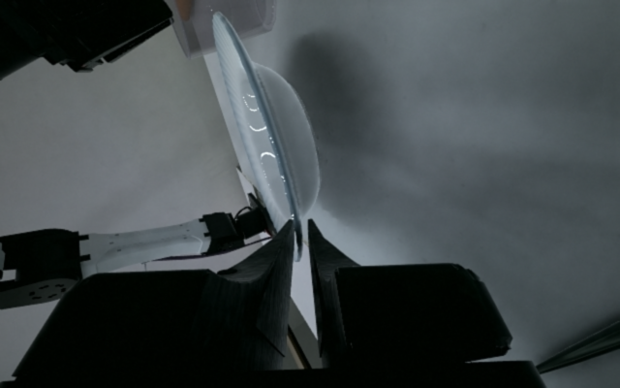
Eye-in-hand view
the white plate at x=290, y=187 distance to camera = 108 mm
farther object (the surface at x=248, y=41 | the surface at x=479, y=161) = the surface at x=248, y=41
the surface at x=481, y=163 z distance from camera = 111 mm
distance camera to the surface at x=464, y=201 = 126 mm
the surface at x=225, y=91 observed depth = 527 mm
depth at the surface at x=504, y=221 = 112 mm
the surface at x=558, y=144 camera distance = 86 mm
